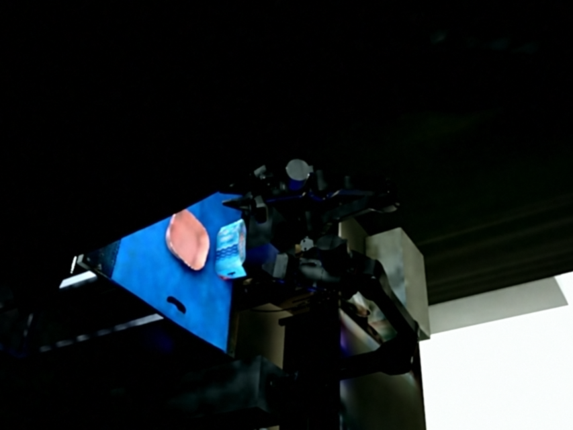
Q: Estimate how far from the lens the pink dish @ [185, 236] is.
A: Maybe 1.51 m.
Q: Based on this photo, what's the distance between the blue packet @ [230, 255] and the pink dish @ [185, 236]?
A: Close to 0.13 m.
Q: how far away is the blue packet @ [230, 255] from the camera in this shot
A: That's 1.57 m.
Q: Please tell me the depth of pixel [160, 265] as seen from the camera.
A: Maybe 1.40 m.
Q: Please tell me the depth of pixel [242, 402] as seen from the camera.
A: 1.60 m.
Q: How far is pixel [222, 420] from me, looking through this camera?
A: The camera is 1.66 m from pixel [222, 420].
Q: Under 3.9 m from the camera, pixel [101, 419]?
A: Yes.
